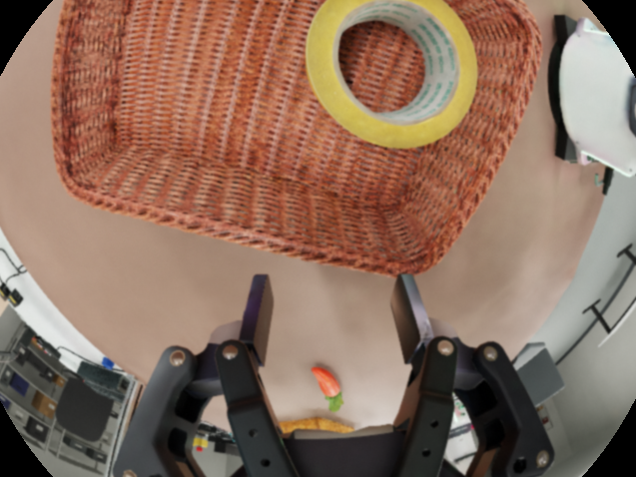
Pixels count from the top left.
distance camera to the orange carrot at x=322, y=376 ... 389 millimetres.
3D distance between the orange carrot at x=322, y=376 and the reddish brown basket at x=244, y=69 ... 448 millimetres.
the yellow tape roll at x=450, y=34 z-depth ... 96 millimetres.
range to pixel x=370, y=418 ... 726 millimetres.
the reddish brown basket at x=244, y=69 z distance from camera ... 146 millimetres.
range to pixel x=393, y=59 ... 144 millimetres.
